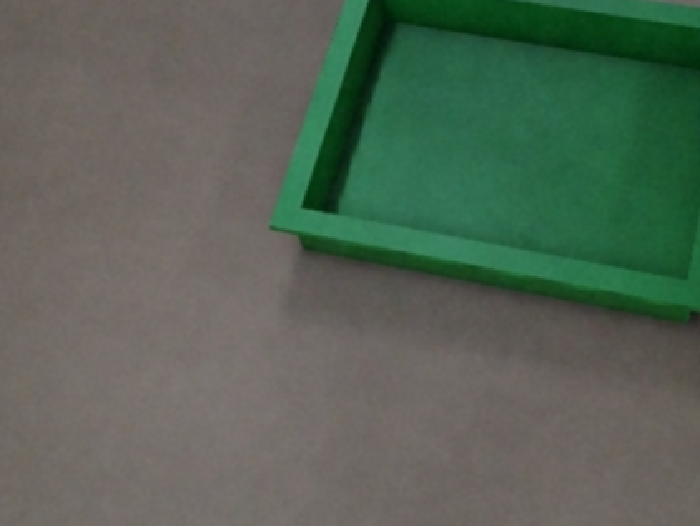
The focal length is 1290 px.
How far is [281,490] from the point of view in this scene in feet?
3.520

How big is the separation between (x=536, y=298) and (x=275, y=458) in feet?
0.860

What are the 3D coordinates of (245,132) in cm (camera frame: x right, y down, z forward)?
(-9.9, -12.3, 123.0)

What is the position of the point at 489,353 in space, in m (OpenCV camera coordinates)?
(0.119, 0.077, 1.098)

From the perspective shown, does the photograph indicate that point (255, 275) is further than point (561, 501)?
Yes

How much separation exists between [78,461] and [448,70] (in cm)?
49.0

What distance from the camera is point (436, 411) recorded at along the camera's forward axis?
1.082 meters

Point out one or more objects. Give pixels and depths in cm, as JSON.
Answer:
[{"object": "tub", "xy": [607, 153], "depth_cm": 115.9}]

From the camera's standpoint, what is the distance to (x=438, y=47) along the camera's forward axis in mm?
1235

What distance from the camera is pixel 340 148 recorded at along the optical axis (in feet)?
3.912

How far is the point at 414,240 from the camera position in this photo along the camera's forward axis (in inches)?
42.44

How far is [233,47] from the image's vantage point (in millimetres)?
1275

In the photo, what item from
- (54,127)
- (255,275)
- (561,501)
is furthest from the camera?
(54,127)

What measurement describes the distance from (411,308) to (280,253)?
133mm

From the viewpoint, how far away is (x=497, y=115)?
1.193m

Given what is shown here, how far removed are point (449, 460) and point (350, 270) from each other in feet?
0.648

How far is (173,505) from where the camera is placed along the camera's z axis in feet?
3.547
